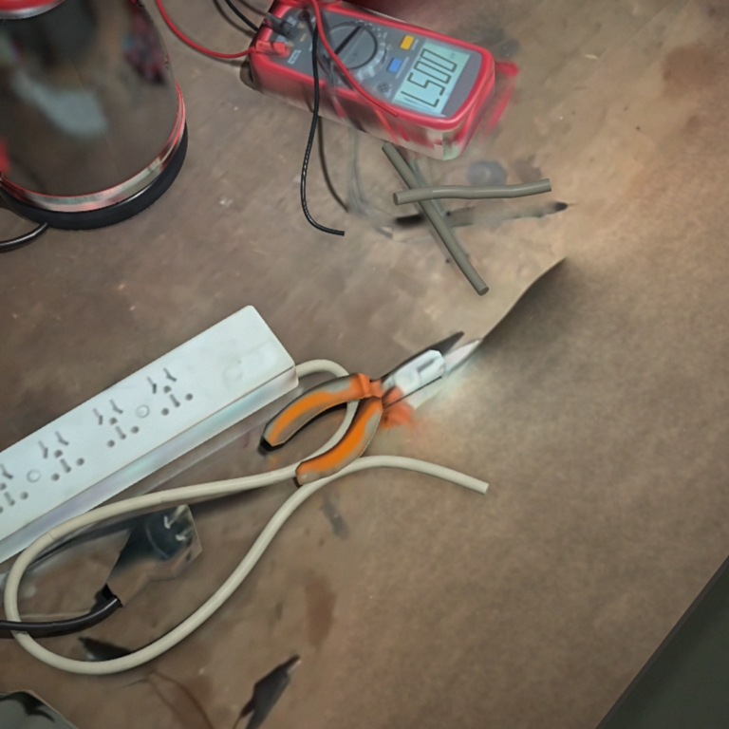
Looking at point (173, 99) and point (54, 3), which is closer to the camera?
point (54, 3)

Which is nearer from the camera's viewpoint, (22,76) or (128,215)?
(22,76)

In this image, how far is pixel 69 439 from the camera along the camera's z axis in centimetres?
130.0

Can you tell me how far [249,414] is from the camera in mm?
1332

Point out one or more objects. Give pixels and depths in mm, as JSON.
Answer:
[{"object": "orange handled pliers", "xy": [279, 433], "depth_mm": 1305}, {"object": "white power strip", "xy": [155, 395], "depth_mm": 1312}, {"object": "black power cord", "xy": [173, 529], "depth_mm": 1273}]

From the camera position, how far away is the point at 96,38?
1.28 meters

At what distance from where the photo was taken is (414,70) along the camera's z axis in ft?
4.67

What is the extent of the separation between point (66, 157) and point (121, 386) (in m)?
0.17

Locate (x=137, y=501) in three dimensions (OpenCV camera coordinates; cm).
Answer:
(-15.5, 9.4, 127.8)

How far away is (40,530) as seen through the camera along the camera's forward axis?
50.71 inches

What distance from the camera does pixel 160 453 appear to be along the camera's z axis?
1.30 metres

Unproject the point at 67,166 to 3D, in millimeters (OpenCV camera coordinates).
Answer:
(-215, -143, 1354)

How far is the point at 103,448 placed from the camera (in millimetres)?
1295

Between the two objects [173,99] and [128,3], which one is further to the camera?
[173,99]

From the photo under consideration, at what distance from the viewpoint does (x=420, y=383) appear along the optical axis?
4.341 feet

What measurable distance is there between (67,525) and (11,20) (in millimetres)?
342

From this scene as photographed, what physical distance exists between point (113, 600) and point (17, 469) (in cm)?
11.7

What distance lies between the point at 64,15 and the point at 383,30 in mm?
286
